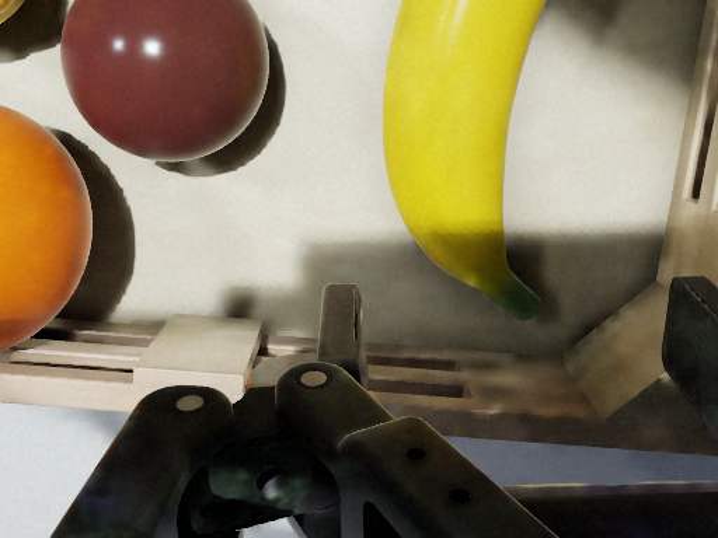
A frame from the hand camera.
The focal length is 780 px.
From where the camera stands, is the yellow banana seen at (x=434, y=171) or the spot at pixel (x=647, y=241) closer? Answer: The yellow banana seen at (x=434, y=171).
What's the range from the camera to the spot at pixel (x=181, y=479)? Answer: 10 centimeters.
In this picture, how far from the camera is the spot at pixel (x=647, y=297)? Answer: 25 centimeters.
